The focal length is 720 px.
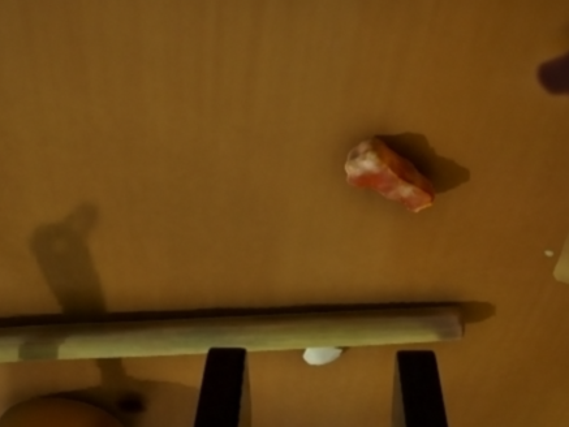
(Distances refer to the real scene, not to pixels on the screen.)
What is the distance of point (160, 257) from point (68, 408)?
0.10 m

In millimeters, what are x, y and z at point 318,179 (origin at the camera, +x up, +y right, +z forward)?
(10, 10, 206)

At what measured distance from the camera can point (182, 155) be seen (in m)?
0.20

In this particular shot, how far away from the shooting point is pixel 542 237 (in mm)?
218

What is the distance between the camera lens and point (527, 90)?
181mm

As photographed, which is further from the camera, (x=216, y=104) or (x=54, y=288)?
(x=54, y=288)

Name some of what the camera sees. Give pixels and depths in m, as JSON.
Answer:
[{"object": "measuring cup", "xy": [57, 419], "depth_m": 0.283}, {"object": "long wooden stick", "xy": [106, 337], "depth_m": 0.248}]

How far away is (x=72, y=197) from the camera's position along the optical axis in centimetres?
21.7

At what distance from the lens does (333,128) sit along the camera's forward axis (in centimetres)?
19.3

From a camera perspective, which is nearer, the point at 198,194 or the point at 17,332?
the point at 198,194

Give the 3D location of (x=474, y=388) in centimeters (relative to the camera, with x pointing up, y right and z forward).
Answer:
(-6.7, 7.3, 27.7)

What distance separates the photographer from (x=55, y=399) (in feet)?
0.96

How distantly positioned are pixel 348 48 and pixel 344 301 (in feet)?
0.32

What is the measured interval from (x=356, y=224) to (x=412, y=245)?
0.02m

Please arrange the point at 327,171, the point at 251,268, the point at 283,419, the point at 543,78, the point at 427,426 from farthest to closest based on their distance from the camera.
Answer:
1. the point at 283,419
2. the point at 251,268
3. the point at 327,171
4. the point at 543,78
5. the point at 427,426

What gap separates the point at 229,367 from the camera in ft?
0.41

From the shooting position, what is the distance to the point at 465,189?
0.676 ft

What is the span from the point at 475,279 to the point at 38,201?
0.14 m
